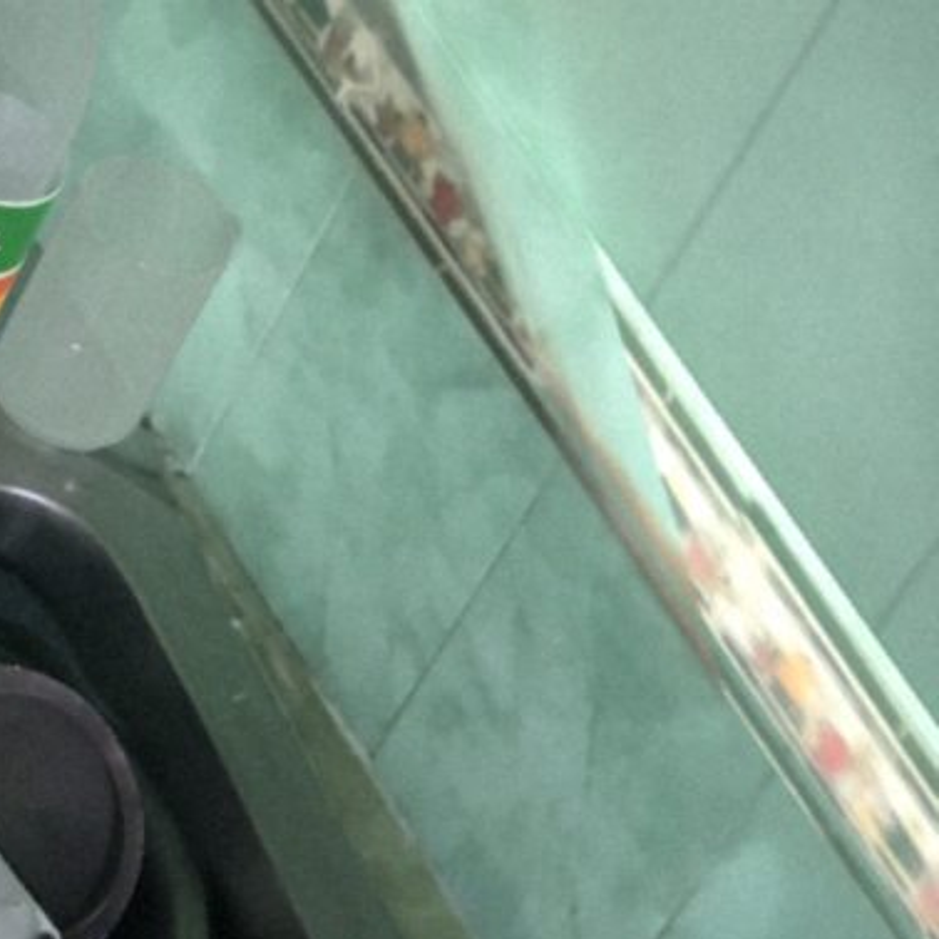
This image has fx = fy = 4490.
the clear container overall length: 16 centimetres
grip width for the clear container: 9 centimetres
